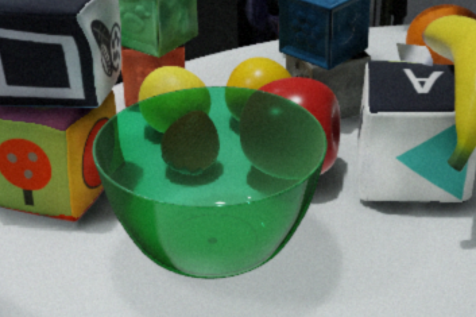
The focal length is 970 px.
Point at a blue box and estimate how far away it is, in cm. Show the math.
Pixel: (331, 20)
Edges: (279, 21), (369, 21)
Size in pixels = 369 − 279 = 90 px
Real size ≈ 7.4 cm
Distance = focal length × real size ÷ size in pixels = 970 × 7.4 ÷ 90 = 79.8 cm
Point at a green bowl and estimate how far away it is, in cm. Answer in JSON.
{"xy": [180, 181], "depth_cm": 70.0}
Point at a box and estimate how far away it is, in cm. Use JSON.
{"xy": [65, 27], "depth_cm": 62.6}
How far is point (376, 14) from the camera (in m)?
2.517
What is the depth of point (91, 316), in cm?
60.8
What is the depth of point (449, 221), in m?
0.688
